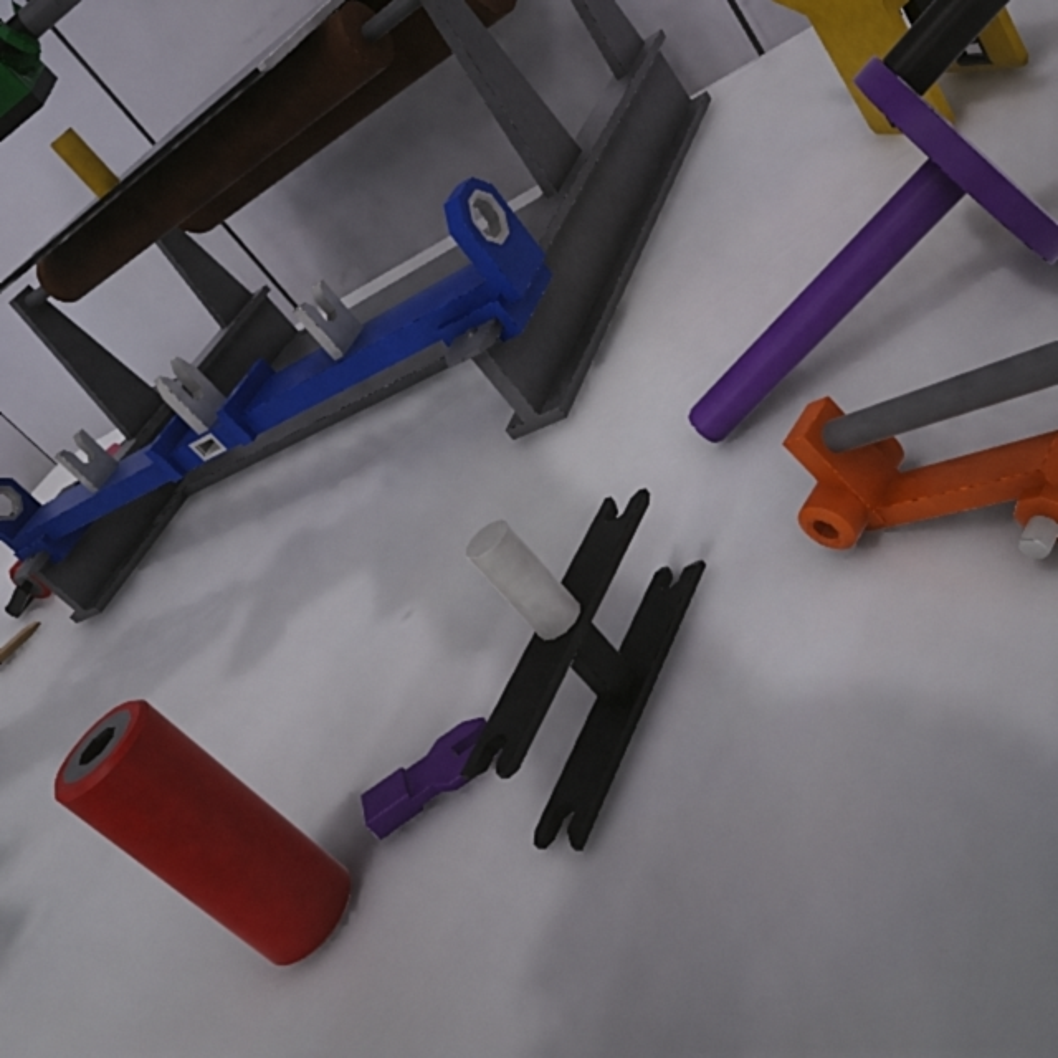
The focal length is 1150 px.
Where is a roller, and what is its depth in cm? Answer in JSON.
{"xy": [257, 890], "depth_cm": 28.4}
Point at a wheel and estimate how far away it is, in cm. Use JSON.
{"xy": [819, 308], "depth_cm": 32.3}
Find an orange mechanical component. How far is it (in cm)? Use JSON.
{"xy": [862, 493], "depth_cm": 26.8}
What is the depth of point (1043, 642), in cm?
22.2
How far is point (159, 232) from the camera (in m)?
0.595
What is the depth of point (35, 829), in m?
0.478
